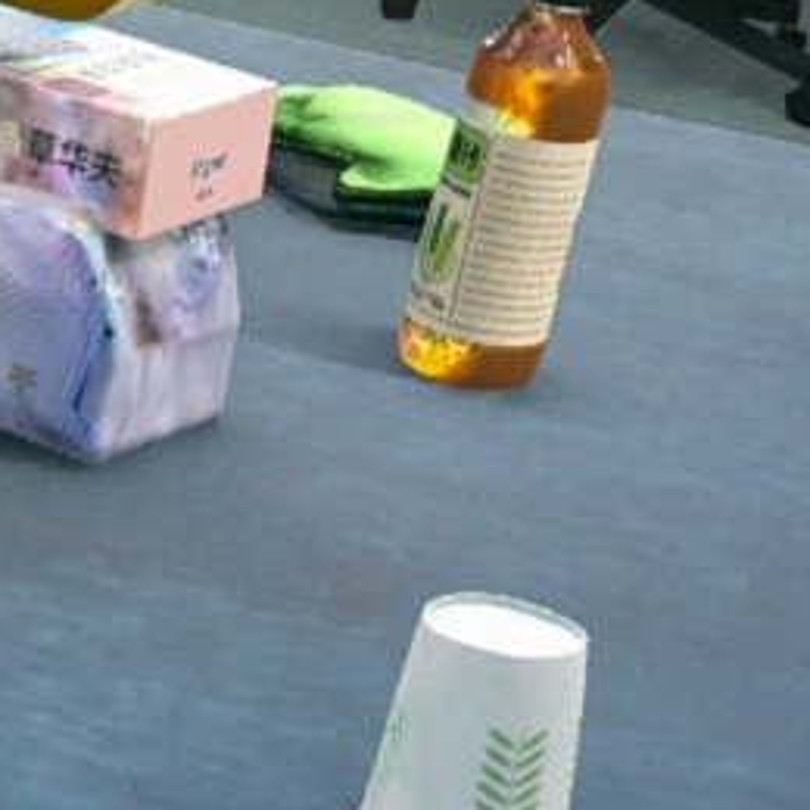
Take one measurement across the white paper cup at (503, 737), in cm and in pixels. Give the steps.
Physical size ≈ 6.2 cm
Endpoints: (386, 725), (576, 745)
Size in pixels = √((576 − 386)² + (745 − 725)²) = 191 px
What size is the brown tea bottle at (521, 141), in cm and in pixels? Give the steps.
Physical size ≈ 17.3 cm
Endpoints: (459, 385), (556, 6)
Size in pixels = √((556 − 459)² + (385 − 6)²) = 391 px
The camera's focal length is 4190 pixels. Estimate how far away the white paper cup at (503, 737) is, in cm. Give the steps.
Depth = focal length × physical size / size in pixels = 4190 × 6.2 / 191 = 136.0 cm
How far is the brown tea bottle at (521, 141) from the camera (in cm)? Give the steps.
Depth = focal length × physical size / size in pixels = 4190 × 17.3 / 391 = 185.4 cm
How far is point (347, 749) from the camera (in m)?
1.449
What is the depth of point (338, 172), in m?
2.074
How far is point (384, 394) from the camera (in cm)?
183.0
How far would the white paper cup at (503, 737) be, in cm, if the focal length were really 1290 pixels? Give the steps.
Depth = focal length × physical size / size in pixels = 1290 × 6.2 / 191 = 41.9 cm
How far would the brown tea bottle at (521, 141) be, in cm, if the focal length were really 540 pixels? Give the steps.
Depth = focal length × physical size / size in pixels = 540 × 17.3 / 391 = 23.9 cm
